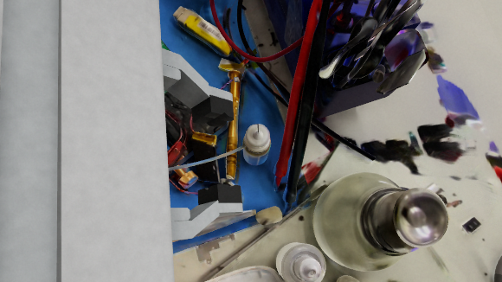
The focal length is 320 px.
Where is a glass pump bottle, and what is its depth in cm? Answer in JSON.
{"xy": [346, 205], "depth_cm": 23.6}
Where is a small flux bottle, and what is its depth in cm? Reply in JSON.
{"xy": [254, 159], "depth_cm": 26.1}
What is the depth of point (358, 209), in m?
0.220
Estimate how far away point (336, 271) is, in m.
0.284
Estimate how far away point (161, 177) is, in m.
0.129
